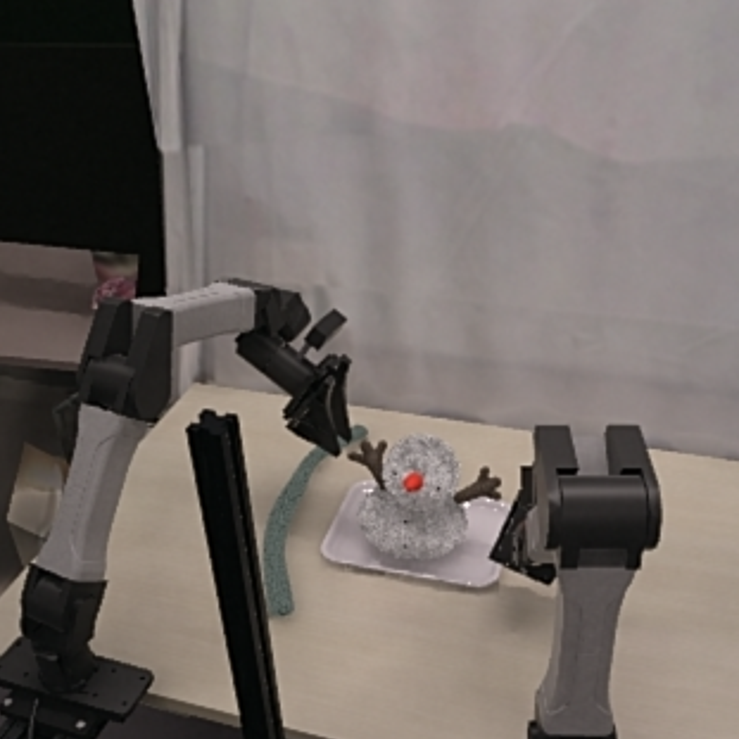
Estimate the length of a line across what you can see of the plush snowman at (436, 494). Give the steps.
True size ≈ 20.3 cm
Edges: (359, 504), (496, 488)
Size in pixels = √((496 - 359)² + (504 - 488)²) = 138 px
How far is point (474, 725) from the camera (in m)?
1.101
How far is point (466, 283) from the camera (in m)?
1.499
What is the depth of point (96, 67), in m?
1.569
